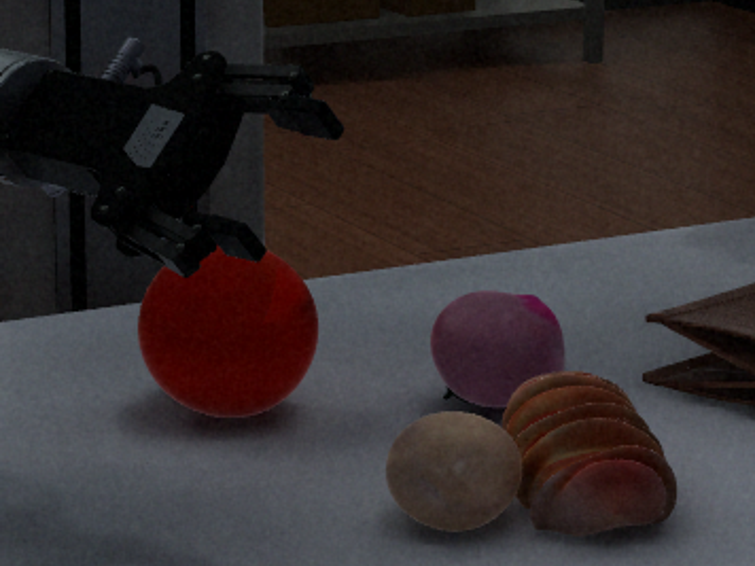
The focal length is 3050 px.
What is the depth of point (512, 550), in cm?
129.3
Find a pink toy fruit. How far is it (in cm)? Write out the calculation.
Location: (495, 344)
Edges: (431, 348), (563, 348)
Size in pixels = 563 - 431 = 132 px
Physical size ≈ 6.4 cm
Depth = focal length · physical size / size in pixels = 3050 · 6.4 / 132 = 147.9 cm
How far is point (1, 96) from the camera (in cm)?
128.9
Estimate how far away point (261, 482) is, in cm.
136.8
